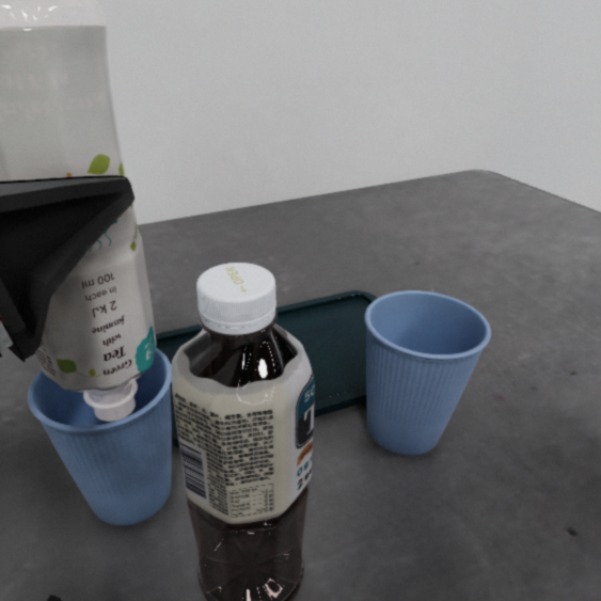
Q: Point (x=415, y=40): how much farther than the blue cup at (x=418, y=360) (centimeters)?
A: 51.4 centimetres
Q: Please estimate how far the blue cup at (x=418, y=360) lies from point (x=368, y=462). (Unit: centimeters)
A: 10.5 centimetres
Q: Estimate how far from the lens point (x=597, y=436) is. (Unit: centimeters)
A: 41.1 centimetres
